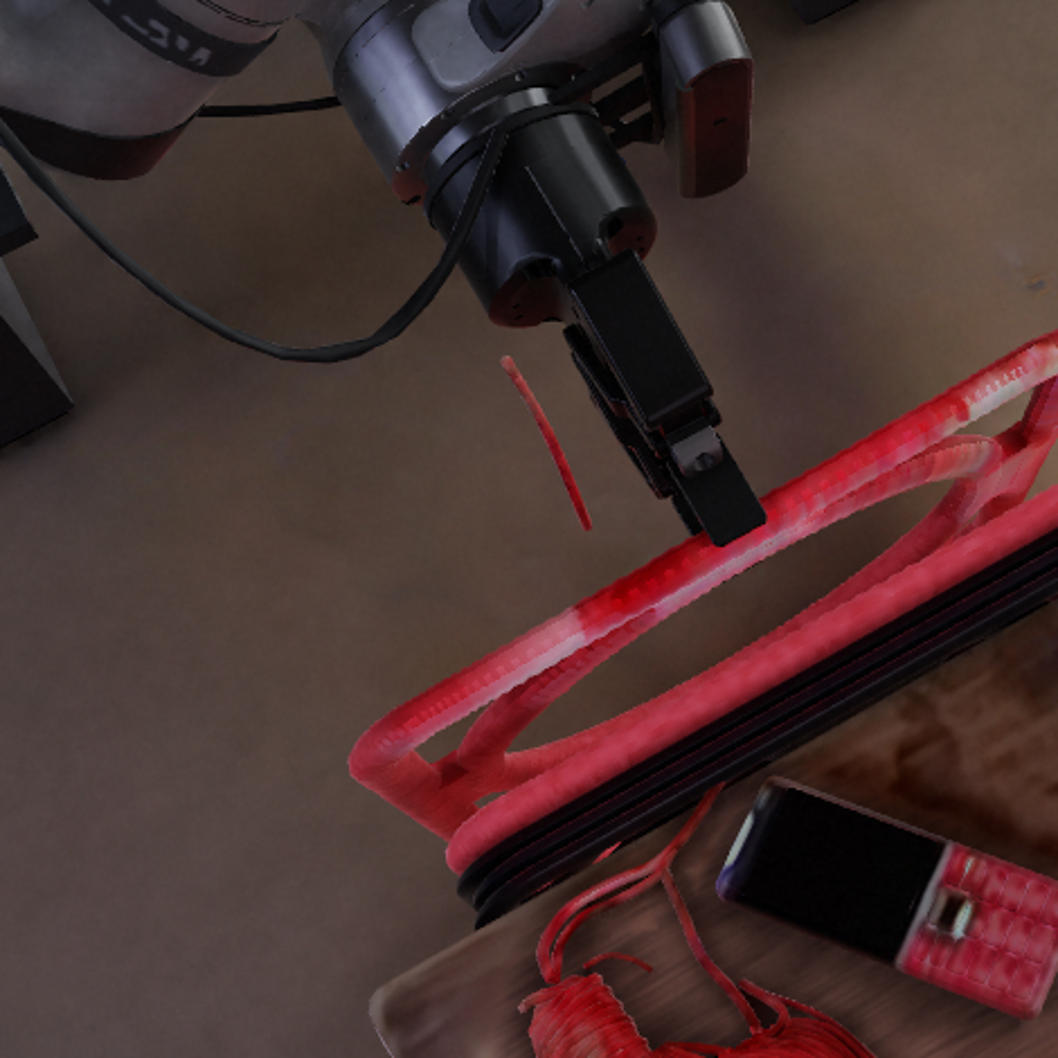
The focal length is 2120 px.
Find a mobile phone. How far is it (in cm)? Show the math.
Pixel: (899, 888)
Endpoints: (873, 961), (925, 830)
Span in the image = √((925 - 873)² + (961 - 830)²) = 141 px
True span ≈ 4.9 cm
Depth = focal length × true span / span in the image = 2120 × 4.9 / 141 = 73.7 cm
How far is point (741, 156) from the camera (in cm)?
85.1
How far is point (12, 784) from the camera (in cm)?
115.3
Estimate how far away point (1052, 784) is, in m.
0.76
